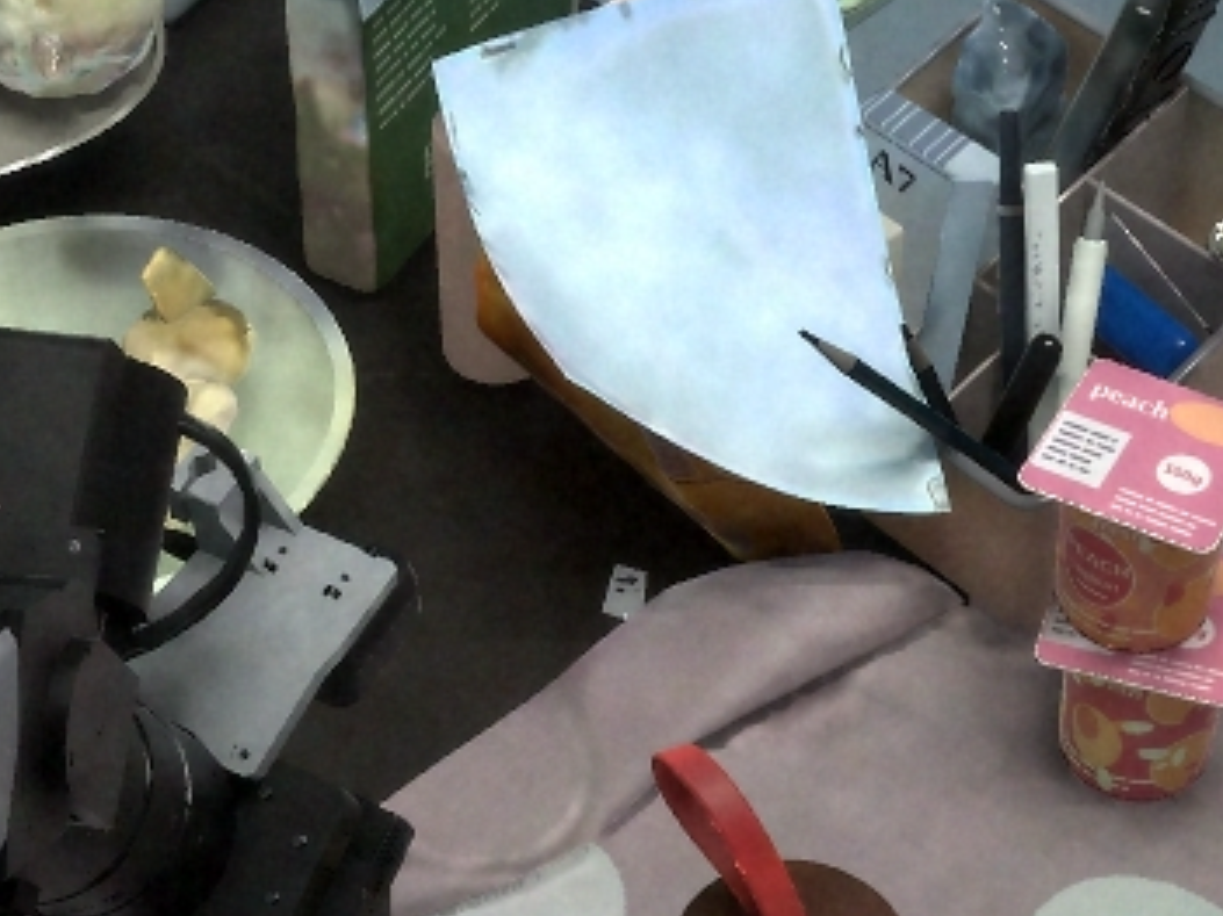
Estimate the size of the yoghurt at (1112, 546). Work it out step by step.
True size ≈ 8.2 cm
Endpoints: (1077, 633), (1178, 386)
Size in the image = √((1178 − 1077)² + (633 − 386)²) = 267 px
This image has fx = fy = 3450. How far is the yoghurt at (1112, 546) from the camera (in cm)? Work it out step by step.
Distance from the camera = focal length × true size / size in the image = 3450 × 8.2 / 267 = 106.0 cm
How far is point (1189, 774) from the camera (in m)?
1.091
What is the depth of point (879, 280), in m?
1.152
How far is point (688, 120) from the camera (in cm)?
116.7
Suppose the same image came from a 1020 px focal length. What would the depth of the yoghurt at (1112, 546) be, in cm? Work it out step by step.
Distance from the camera = focal length × true size / size in the image = 1020 × 8.2 / 267 = 31.3 cm
